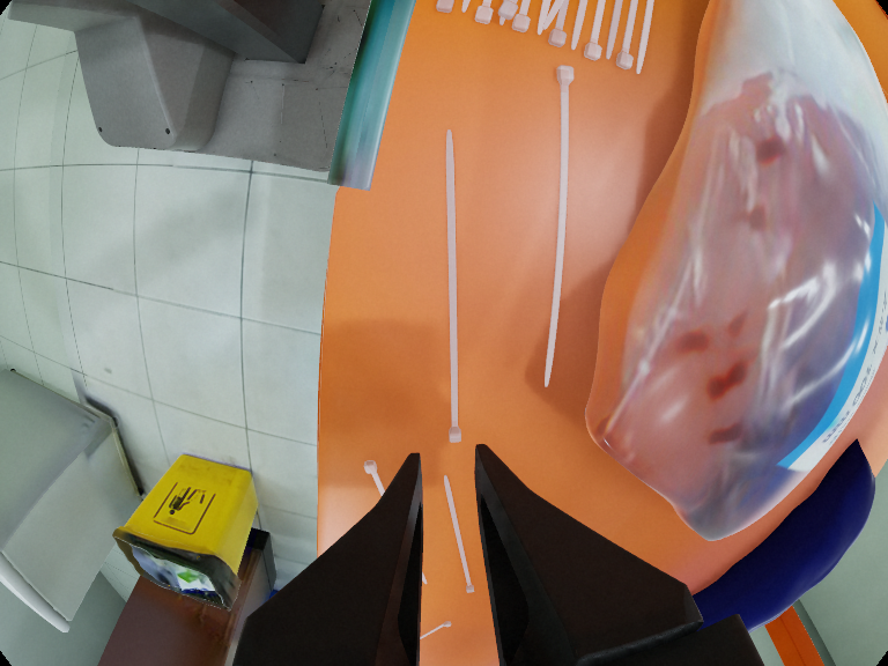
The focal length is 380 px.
sideways move to the white zip tie at <454, 430> ... 3 millimeters to the right
fingertip-to-surface at <655, 200> distance ... 100 millimeters
claw tip to the surface at <693, 128> distance ... 123 millimeters
